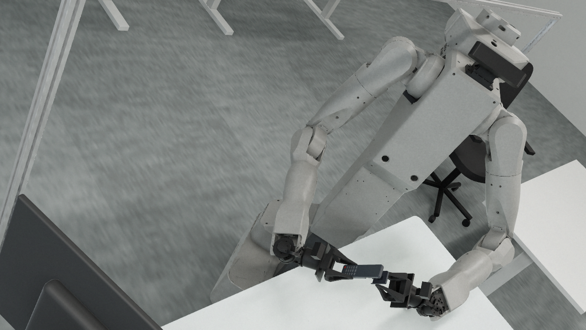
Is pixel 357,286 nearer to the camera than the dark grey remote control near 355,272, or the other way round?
The dark grey remote control near 355,272
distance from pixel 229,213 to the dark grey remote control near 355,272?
1.45 m
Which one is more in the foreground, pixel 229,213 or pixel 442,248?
Pixel 442,248
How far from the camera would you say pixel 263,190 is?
3.18 m
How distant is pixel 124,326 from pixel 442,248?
1.61 m
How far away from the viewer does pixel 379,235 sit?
2.06 m
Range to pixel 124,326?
0.87 m
